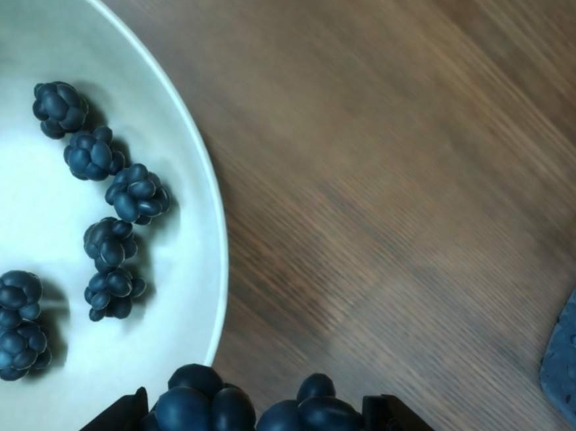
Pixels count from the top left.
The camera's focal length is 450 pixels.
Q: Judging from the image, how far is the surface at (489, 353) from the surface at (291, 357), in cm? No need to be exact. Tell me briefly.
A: Estimated: 11 cm.
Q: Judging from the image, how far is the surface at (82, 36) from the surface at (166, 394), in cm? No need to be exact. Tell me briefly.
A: Estimated: 12 cm.
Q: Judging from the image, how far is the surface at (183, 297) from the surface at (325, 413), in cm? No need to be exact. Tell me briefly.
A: Estimated: 10 cm.
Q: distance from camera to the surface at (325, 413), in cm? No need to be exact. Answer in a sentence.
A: I'd estimate 7 cm.
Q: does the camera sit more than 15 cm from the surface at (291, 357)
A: Yes
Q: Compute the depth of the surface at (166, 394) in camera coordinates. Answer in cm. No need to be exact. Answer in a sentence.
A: The camera is 8 cm from the surface at (166, 394).
